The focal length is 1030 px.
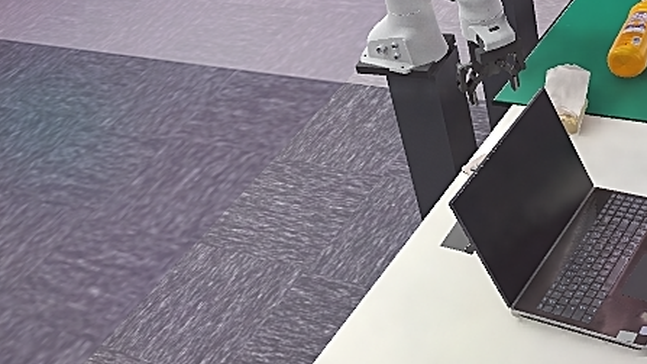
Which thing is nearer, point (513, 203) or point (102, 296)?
point (513, 203)

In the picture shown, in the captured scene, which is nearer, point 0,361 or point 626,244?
point 626,244

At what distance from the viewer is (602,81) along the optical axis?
2.388 metres

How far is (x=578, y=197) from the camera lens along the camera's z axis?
6.682ft

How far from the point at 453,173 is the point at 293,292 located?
76.5 centimetres

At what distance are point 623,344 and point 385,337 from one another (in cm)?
42.9

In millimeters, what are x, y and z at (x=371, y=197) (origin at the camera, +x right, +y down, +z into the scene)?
(162, 54, 3508)

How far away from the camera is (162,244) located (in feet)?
11.801

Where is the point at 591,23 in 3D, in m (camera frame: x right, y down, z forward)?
(0.673, -0.396, 2.599)

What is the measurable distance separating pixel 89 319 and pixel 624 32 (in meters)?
1.930

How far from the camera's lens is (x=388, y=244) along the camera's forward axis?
3.294 m

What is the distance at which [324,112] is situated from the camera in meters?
4.011

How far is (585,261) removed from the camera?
6.282ft

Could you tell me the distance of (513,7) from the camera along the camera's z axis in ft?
9.559

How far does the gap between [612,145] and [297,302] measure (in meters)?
1.289

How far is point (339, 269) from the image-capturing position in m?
3.259

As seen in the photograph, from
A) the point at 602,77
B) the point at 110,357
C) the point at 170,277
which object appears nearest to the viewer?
the point at 602,77
